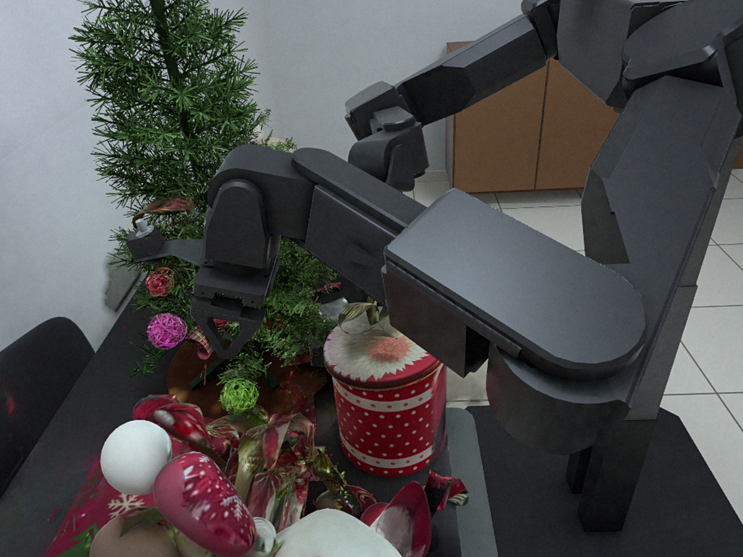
How wide must the gripper open to fit around the green wicker ball located at (232, 395)?
[A] 0.8 inches [B] 0.6 inches [C] 1.2 inches [D] 1.8 inches
[D]
Estimate the distance that separates the gold striped ribbon bow located at (351, 310) and the pink wicker ball located at (162, 326).
[A] 14.3 inches [B] 9.5 inches
[B]
What distance is there between the round red tin located at (399, 424) and the green wicker ball located at (232, 395)?
[A] 8.7 inches [B] 13.6 inches
[A]
